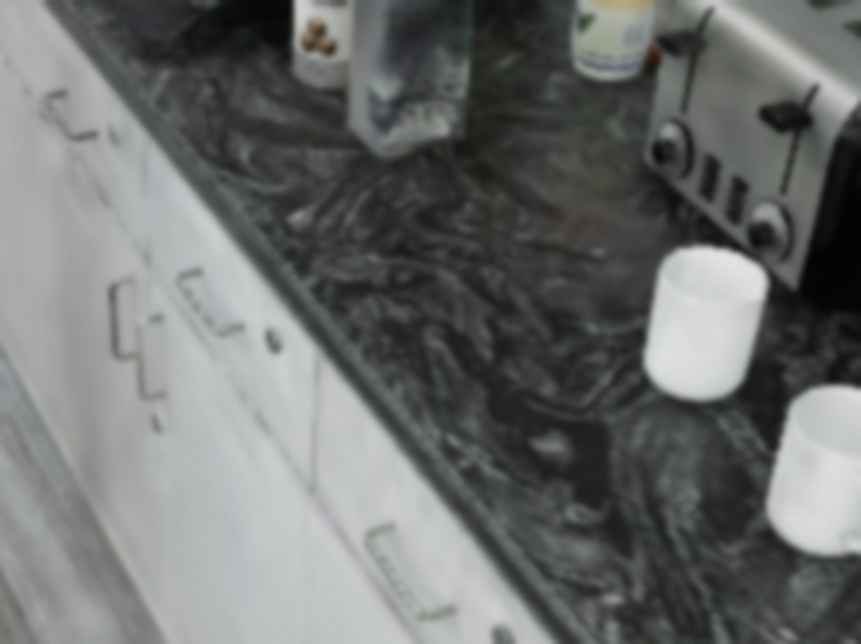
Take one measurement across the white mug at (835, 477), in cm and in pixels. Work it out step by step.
Physical size ≈ 11.3 cm
Edges: (817, 552), (858, 389)
Size in the image = √((858 − 817)² + (552 − 389)²) = 168 px
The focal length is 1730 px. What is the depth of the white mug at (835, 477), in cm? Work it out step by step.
Depth = focal length × physical size / size in the image = 1730 × 11.3 / 168 = 116.4 cm
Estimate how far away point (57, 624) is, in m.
2.36
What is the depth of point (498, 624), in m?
1.24
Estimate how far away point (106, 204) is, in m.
1.92
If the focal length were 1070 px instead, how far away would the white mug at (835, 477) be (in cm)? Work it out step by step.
Depth = focal length × physical size / size in the image = 1070 × 11.3 / 168 = 72.0 cm
